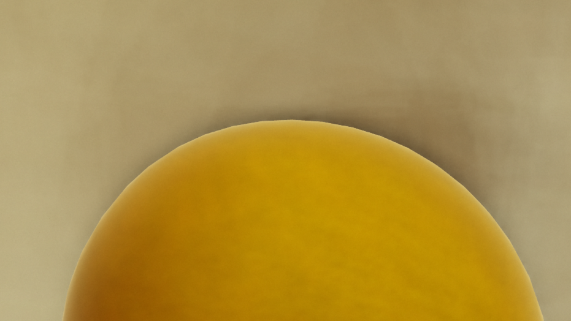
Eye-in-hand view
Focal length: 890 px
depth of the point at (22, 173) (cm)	17
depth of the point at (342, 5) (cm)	15
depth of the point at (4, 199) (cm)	17
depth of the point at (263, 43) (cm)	16
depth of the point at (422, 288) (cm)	11
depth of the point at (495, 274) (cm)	12
